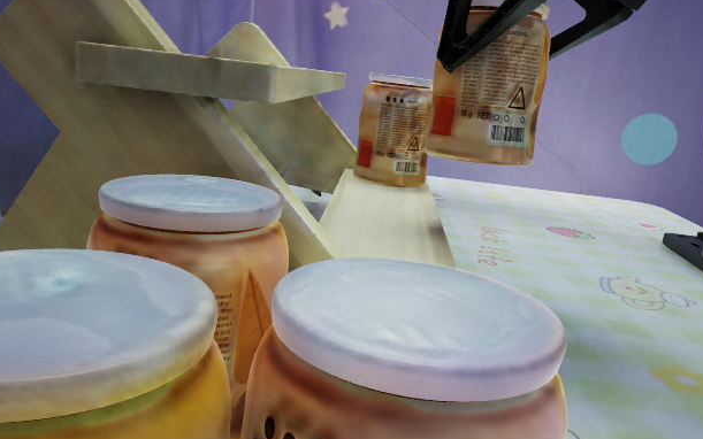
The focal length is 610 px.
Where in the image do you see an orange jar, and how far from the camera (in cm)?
[473,117], 33.5 cm

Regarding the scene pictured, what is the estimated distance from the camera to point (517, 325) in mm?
111

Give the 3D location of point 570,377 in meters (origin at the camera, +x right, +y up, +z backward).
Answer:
(0.108, -0.078, -0.297)

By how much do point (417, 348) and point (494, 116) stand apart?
10.13 inches

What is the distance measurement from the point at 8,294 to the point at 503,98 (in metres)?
0.281

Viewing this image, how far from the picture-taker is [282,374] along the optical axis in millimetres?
105

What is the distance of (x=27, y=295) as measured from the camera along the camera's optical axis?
0.099 m

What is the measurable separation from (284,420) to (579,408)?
0.208m

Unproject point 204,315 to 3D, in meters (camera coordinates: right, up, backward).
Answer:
(-0.024, -0.016, -0.100)

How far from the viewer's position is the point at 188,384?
0.095 meters

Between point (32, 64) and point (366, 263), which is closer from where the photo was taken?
point (366, 263)

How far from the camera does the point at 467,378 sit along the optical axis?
92mm

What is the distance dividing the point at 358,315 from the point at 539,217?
61.4cm

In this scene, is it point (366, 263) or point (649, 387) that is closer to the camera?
point (366, 263)

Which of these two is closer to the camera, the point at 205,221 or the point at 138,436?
the point at 138,436

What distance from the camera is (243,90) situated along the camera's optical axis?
0.228 metres

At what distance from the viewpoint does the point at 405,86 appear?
1.614ft

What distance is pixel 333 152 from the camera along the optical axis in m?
0.574
